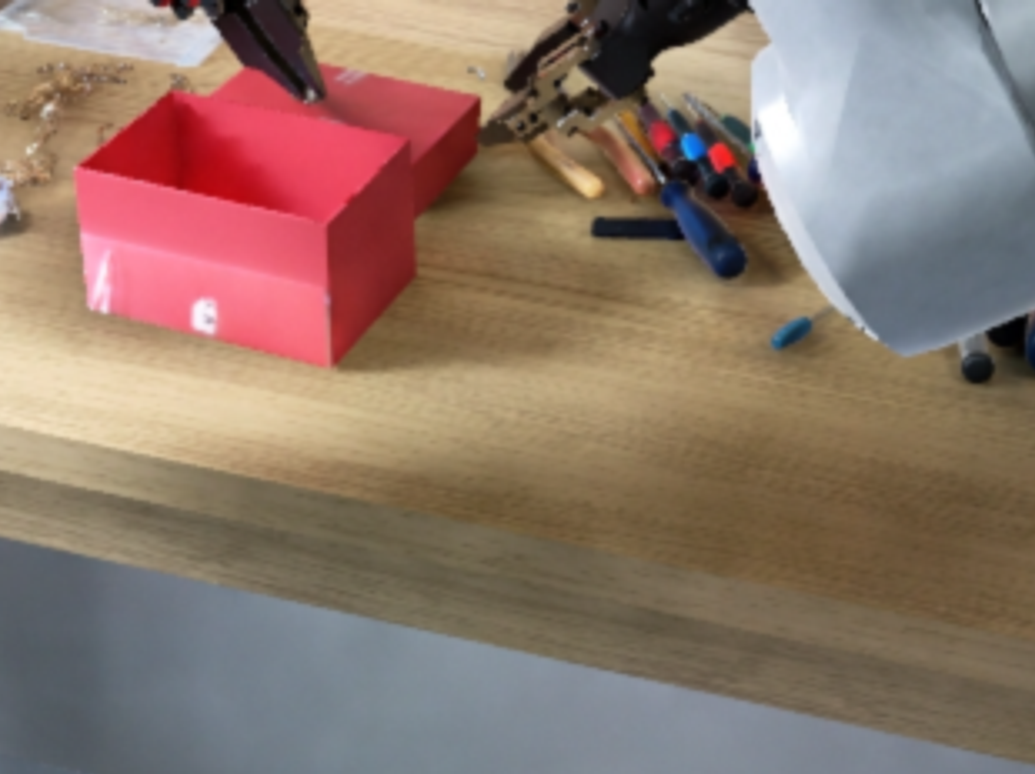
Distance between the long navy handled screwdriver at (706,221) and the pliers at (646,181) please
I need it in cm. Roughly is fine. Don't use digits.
seven centimetres
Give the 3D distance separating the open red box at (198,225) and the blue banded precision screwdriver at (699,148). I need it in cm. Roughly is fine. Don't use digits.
thirty-two centimetres
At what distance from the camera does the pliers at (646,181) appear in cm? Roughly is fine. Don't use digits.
one hundred seven centimetres
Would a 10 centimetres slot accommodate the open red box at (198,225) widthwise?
no
